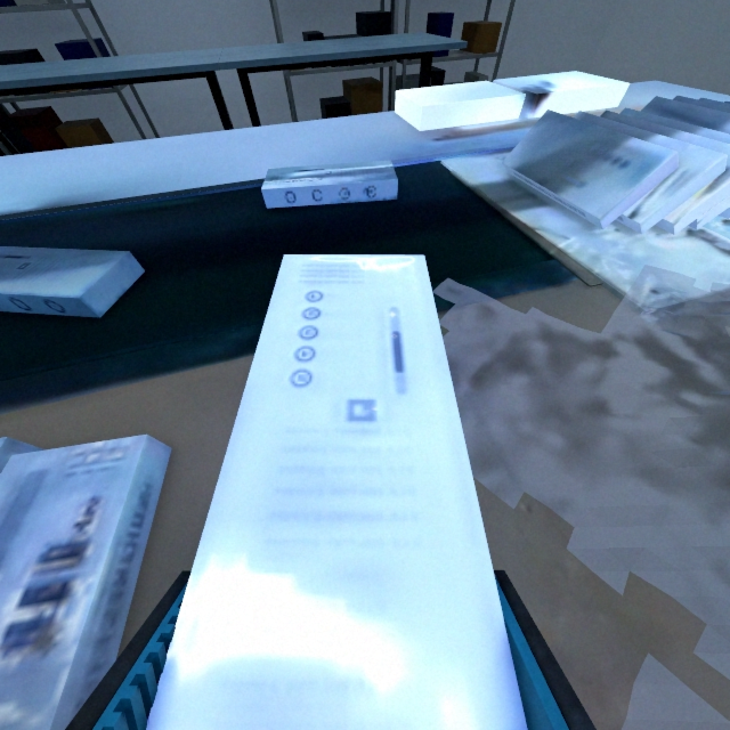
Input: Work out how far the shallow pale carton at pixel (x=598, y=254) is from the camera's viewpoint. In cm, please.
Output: about 33.6 cm
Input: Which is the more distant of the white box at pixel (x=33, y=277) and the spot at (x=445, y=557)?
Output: the white box at pixel (x=33, y=277)
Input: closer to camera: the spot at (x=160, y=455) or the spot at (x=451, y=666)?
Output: the spot at (x=451, y=666)
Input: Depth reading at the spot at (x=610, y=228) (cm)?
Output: about 37.1 cm
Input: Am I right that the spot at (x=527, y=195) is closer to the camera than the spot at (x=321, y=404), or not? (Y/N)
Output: N
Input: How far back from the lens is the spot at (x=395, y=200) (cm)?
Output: about 46.3 cm
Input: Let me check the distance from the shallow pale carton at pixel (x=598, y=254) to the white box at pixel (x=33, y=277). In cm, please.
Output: about 66.9 cm
